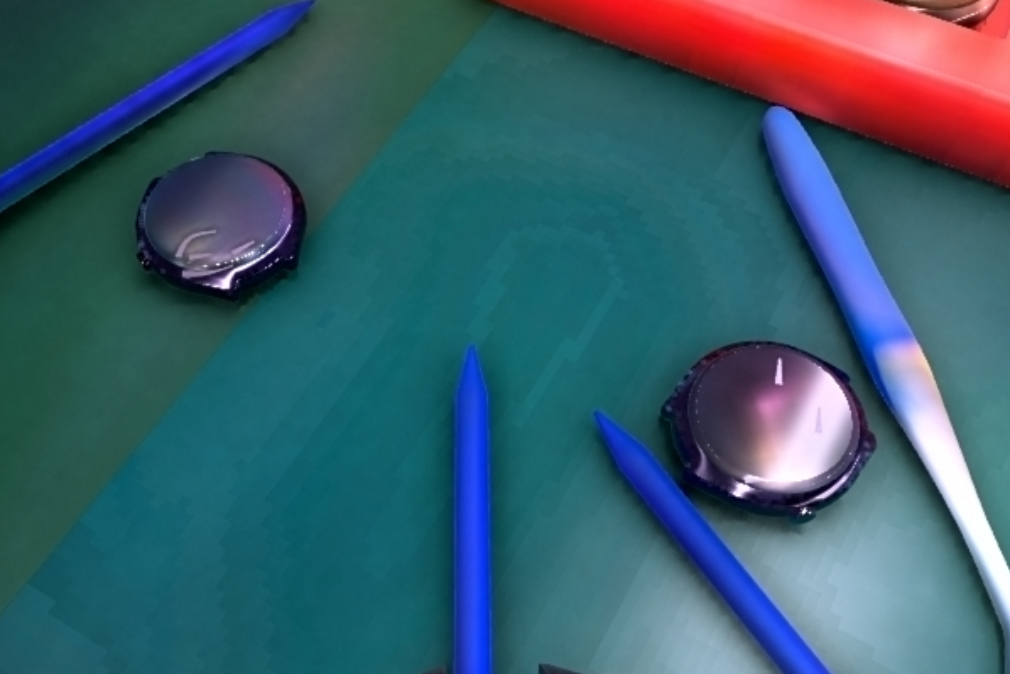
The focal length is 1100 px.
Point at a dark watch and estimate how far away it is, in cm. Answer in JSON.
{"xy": [781, 451], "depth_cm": 26.3}
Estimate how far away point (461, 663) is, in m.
0.244
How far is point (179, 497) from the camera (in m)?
0.275
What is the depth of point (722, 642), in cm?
25.4
